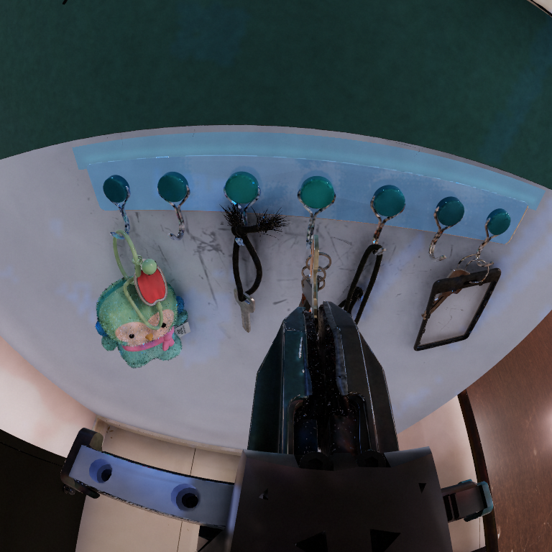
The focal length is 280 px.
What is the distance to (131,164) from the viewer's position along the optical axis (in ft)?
0.506

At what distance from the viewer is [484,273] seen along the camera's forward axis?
0.177 metres

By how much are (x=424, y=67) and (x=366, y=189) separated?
80mm

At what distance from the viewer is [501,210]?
14.4 centimetres

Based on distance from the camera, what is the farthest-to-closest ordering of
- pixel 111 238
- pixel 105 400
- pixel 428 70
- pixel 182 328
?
pixel 105 400 > pixel 182 328 > pixel 111 238 > pixel 428 70

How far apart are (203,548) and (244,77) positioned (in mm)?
173

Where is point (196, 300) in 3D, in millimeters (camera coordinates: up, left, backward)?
(-22, 72, -249)

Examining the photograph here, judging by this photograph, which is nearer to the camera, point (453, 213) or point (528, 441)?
point (453, 213)

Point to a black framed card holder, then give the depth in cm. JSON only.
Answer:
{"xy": [440, 318], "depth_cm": 22.3}

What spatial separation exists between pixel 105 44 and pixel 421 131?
182 mm

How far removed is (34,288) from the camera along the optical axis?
27.5 cm

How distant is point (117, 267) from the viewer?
228mm

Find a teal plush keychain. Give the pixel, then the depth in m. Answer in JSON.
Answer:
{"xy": [123, 320], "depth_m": 0.193}

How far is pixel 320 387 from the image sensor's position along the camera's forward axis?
7.2 cm

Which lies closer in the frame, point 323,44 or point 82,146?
point 323,44

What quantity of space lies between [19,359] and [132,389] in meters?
0.419

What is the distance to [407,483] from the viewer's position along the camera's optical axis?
0.034 metres

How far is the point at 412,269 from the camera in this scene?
199 mm

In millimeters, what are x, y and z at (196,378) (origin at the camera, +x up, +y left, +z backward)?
(-151, 117, -388)
